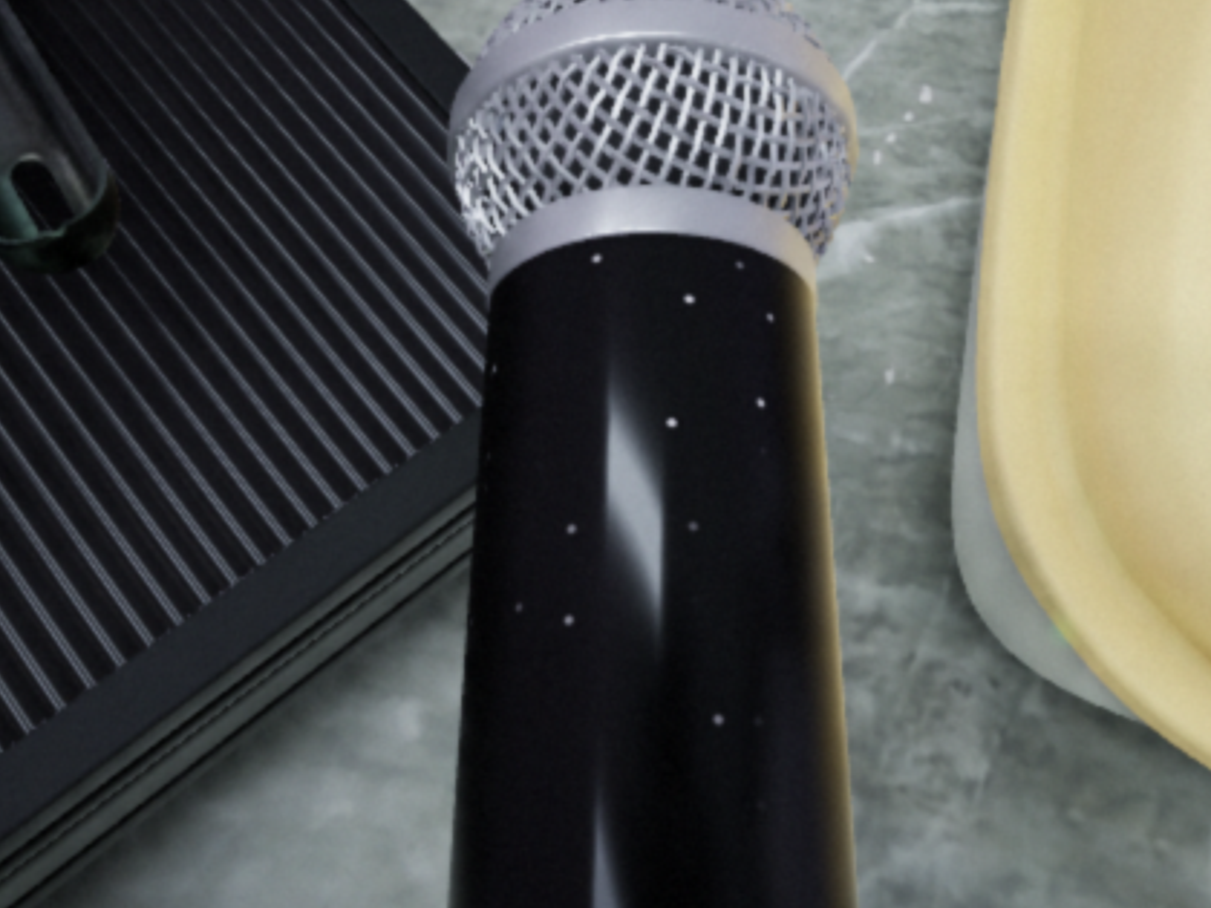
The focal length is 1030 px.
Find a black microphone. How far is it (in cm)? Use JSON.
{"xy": [638, 713], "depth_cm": 8.7}
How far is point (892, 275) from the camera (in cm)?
29.1
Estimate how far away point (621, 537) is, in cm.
9.4
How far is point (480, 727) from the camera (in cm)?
9.5
